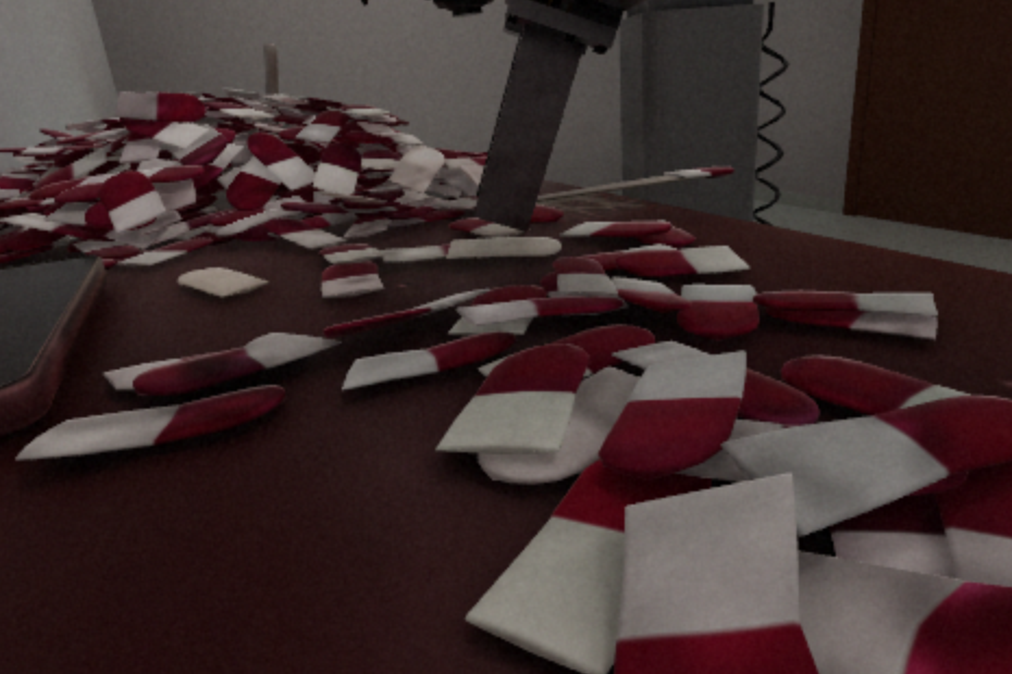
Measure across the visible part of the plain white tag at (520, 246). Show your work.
Physical span ≈ 5.0 cm
Endpoints: (448, 248), (561, 245)
Apparent span = √((561 - 448)² + (248 - 245)²) = 113 px
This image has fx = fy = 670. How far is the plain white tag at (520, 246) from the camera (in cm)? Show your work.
Distance from the camera = focal length · physical span / apparent span = 670 · 5.0 / 113 = 29.6 cm
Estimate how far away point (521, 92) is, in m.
0.249
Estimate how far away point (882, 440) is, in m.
0.115
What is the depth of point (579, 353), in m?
0.174
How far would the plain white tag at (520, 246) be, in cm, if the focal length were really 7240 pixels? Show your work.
Distance from the camera = focal length · physical span / apparent span = 7240 · 5.0 / 113 = 320.4 cm
